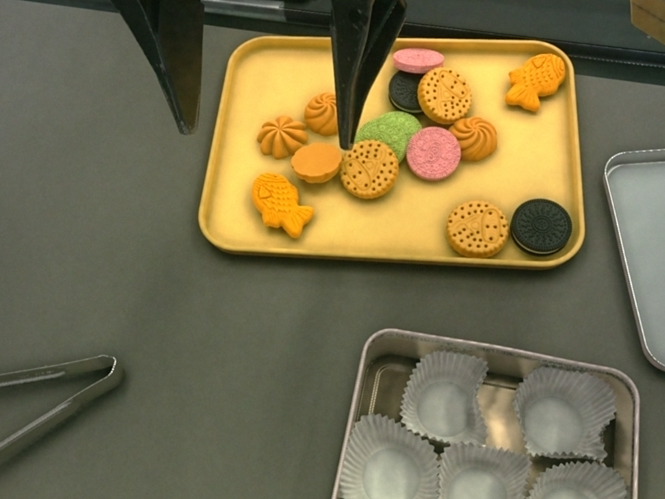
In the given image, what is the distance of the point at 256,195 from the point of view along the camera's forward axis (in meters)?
0.590

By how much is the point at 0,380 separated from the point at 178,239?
0.172m

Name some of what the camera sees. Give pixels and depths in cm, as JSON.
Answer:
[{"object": "pink round cookie", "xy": [430, 146], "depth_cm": 60.3}, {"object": "orange scalloped cookie", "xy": [289, 135], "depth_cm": 62.1}, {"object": "paper cup", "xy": [568, 422], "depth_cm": 51.1}, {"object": "orange fish shaped cookie", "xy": [267, 189], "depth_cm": 59.1}]

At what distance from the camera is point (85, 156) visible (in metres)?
0.646

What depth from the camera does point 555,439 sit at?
507mm

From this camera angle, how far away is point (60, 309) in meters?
0.580

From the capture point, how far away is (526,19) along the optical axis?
2.229ft

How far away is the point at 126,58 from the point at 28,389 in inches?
12.77

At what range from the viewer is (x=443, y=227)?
0.585m

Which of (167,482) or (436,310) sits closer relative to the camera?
(167,482)

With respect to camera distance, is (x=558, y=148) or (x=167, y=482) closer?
(x=167, y=482)

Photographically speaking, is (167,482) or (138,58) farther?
(138,58)

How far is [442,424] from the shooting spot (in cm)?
51.7

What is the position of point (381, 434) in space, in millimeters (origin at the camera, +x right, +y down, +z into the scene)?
(34, 130, 508)

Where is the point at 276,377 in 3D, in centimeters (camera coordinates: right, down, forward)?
(-4.2, 9.6, 54.3)

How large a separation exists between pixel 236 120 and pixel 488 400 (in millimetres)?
324

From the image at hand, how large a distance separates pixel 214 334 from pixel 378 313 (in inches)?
5.05

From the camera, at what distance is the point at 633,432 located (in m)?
0.465
